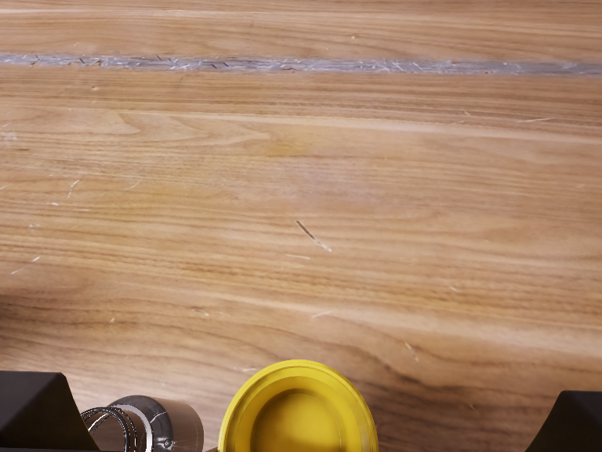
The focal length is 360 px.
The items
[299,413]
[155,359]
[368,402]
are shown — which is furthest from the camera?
[155,359]

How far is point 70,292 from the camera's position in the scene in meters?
0.273

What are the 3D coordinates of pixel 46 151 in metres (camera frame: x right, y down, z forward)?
(-0.249, -0.072, 0.350)

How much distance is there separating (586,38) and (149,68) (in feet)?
1.498

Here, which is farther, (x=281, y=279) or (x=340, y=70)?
(x=340, y=70)

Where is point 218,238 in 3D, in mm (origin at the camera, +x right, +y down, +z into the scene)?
(-66, 10, 284)

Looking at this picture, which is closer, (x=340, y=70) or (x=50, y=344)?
(x=50, y=344)

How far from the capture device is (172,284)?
0.269 metres

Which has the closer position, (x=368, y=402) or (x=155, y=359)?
(x=368, y=402)

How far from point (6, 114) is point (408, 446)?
0.483 m

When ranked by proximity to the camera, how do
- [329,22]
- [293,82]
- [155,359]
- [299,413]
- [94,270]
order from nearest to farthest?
[299,413] → [155,359] → [94,270] → [293,82] → [329,22]

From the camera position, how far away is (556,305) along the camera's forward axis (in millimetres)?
236

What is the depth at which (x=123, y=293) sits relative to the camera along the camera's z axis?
0.269 m

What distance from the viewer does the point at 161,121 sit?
1.167 ft

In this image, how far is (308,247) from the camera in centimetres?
27.3

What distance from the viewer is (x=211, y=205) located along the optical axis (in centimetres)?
30.0

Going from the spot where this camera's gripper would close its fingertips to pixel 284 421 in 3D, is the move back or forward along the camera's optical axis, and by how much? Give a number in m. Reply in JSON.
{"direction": "forward", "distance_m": 0.021}

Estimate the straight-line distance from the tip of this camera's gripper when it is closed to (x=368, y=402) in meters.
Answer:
0.095

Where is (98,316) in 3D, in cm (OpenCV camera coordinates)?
(-14.8, 6.6, 26.2)

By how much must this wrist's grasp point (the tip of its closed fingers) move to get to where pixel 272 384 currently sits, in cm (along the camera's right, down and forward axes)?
(-0.9, -2.7, 0.2)

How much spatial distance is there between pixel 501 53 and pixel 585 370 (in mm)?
297

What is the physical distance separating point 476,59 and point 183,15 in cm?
34.5

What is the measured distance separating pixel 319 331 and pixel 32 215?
0.886ft

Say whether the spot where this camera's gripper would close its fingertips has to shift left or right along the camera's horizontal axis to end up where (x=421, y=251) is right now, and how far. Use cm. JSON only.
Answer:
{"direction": "right", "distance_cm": 9.1}

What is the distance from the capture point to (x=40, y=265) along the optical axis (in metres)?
0.288

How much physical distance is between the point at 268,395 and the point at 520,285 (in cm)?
19.1

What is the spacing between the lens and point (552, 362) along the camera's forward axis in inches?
8.67
